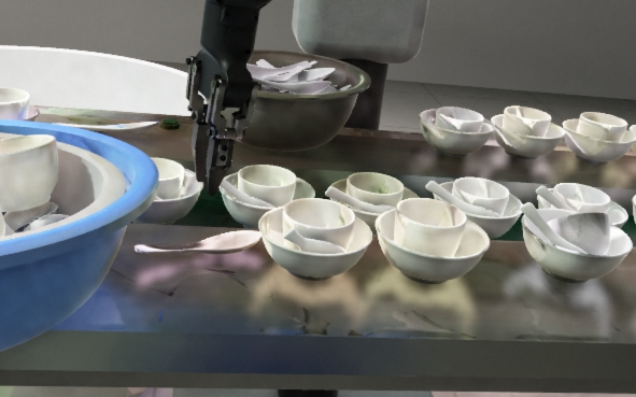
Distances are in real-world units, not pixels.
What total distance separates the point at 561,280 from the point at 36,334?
516mm

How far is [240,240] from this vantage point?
763 mm

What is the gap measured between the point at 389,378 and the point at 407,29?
68.7cm

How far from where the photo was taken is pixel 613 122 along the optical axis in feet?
3.85

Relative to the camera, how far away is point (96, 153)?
719mm

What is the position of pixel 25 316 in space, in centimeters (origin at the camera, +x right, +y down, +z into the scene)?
(-21.0, 8.5, 53.0)

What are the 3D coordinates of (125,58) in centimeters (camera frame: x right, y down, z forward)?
(-54.1, -39.3, 208.4)

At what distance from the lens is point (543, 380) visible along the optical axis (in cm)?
71.5

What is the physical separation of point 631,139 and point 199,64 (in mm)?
754

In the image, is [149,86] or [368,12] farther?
[149,86]

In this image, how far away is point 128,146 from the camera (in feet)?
2.29

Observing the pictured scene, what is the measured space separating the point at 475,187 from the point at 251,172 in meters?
0.29

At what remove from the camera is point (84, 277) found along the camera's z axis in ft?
1.85

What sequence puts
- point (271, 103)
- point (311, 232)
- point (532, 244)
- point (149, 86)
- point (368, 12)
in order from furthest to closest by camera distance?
point (149, 86)
point (368, 12)
point (271, 103)
point (532, 244)
point (311, 232)

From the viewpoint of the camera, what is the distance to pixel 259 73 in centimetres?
107.9

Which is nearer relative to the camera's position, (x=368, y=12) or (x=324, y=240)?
(x=324, y=240)

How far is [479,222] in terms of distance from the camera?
0.89 meters
